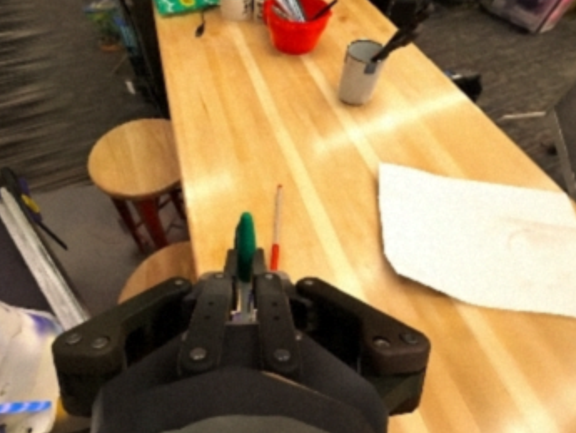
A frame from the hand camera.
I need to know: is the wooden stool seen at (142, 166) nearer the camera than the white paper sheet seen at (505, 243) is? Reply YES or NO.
NO.

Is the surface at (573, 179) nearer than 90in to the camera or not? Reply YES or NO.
YES.

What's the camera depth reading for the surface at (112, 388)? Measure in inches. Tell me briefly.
The surface at (112, 388) sits about 3.3in away.

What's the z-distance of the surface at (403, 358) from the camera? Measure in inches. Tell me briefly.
It's 4.2in away.

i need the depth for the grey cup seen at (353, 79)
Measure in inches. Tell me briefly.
It's 22.6in away.

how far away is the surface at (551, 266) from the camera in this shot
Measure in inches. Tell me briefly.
Roughly 18.7in from the viewpoint.

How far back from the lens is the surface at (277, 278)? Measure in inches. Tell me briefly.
Roughly 5.9in.

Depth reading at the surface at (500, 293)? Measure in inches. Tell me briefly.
The depth is 17.4in.

